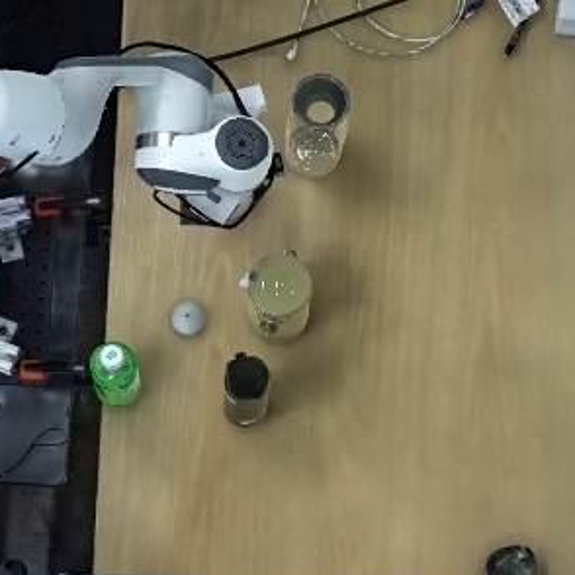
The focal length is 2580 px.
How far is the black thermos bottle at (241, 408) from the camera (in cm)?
380.9
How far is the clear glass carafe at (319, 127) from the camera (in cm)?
372.2
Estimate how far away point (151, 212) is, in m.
3.861
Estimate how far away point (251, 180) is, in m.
3.384
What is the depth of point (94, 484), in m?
4.525
